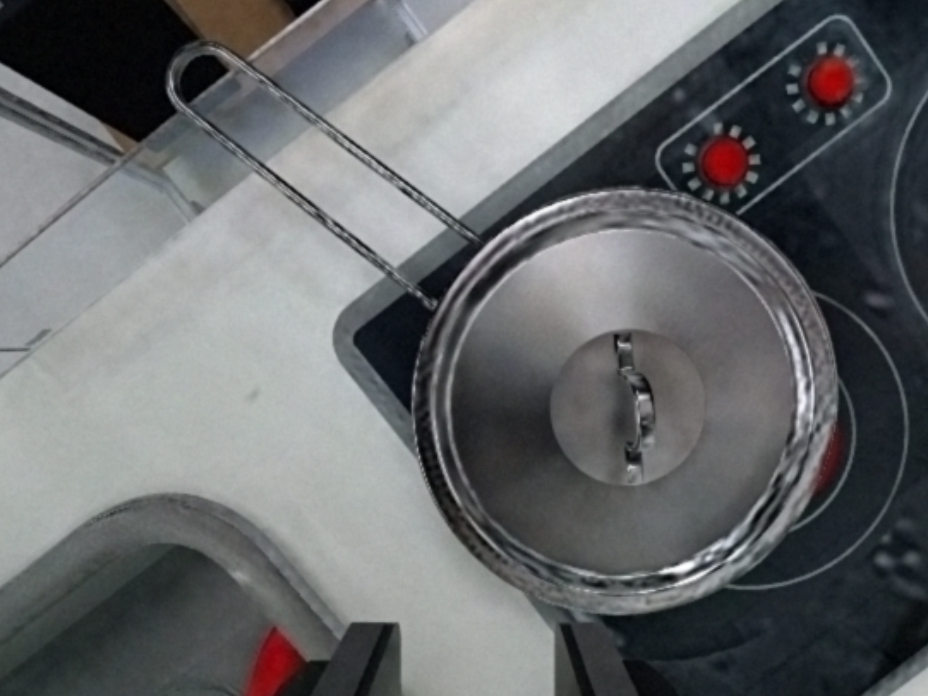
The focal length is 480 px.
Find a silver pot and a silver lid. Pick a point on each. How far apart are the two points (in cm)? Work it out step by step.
Silver pot: pixel (211, 129), depth ≈ 10.1 cm
Silver lid: pixel (602, 455), depth ≈ 10.9 cm
Difference across the image ≈ 10.9 cm
Depth difference = 10.9 - 10.1 = 0.8 cm
Total distance = √(difference across the image² + depth difference²) = √(10.9² + 0.8²) = 10.9 cm
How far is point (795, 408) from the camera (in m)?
0.113
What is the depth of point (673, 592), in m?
0.112
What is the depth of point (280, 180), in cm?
10.3
